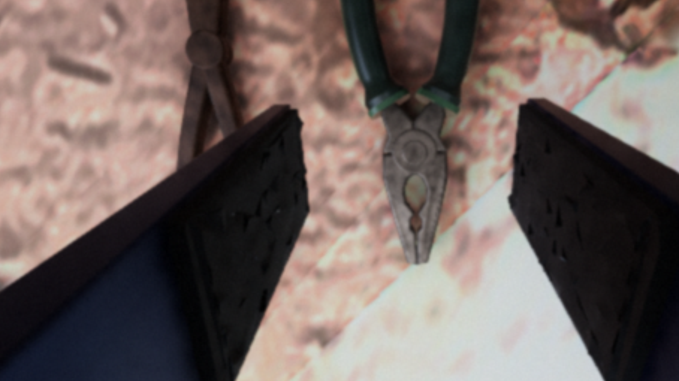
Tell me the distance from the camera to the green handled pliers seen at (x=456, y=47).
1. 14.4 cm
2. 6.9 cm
1.

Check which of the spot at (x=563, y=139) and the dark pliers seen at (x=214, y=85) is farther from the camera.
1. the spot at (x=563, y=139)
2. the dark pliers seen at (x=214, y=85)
2.

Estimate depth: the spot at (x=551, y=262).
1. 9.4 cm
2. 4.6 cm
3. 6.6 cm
3.

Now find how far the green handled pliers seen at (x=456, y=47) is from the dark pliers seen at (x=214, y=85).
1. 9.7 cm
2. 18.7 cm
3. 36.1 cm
1.

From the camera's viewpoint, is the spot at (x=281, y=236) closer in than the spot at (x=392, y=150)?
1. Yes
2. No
1.

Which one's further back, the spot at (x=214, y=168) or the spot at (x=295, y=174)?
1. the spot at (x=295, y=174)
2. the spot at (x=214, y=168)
1.

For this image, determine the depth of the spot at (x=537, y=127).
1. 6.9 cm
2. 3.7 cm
1.

